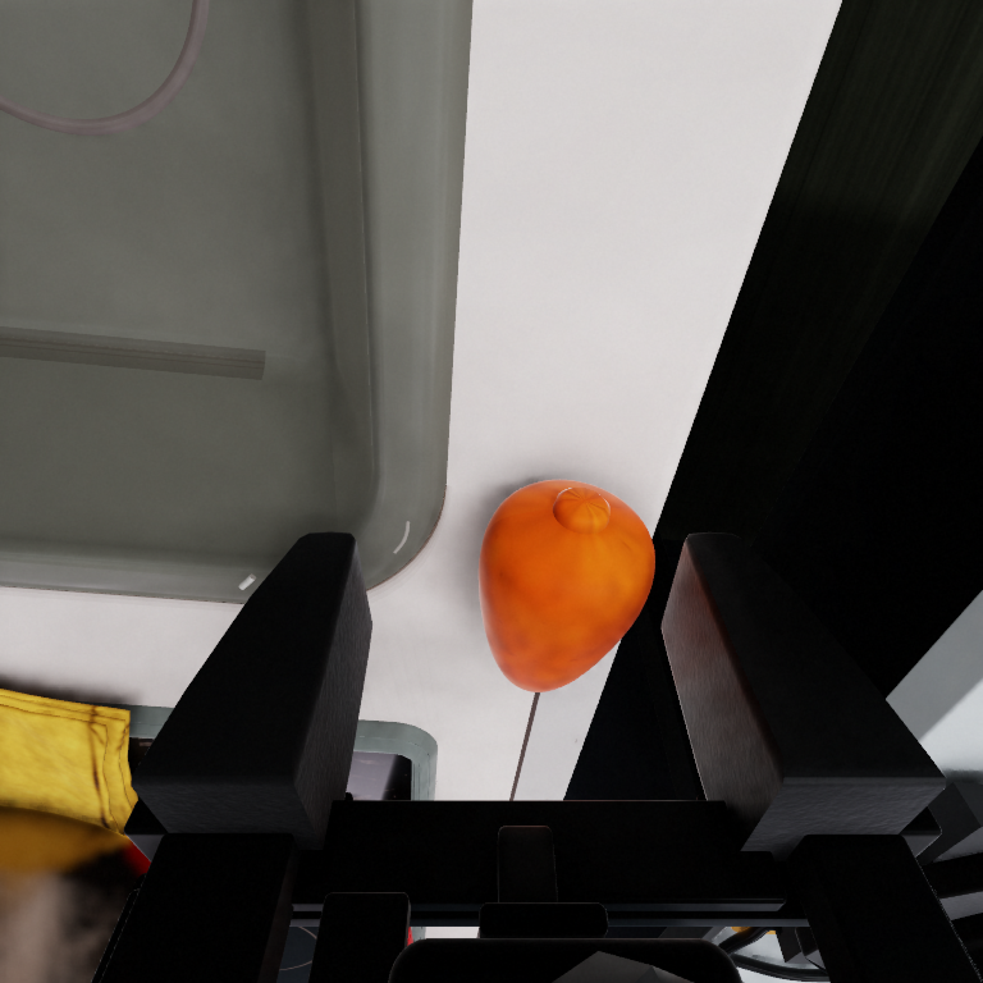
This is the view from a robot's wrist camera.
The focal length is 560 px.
**How far does pixel <73, 36> sit to either side of the jaws?
Options: right by 8.8 centimeters | left by 8.8 centimeters**
left by 8.8 centimeters

**Left or right: where is pixel <438, 283> relative to the jaws?
Options: left | right**
left

**How far are the gripper fingertips from pixel <466, 412>?
Options: 0.8 centimeters | 1.6 centimeters | 3.2 centimeters | 6.3 centimeters**
3.2 centimeters

**How far forward of the tool tip is pixel <73, 36>, along the tool axis?
Options: 51.8 centimeters | 13.8 centimeters | 7.1 centimeters | 26.7 centimeters**
7.1 centimeters

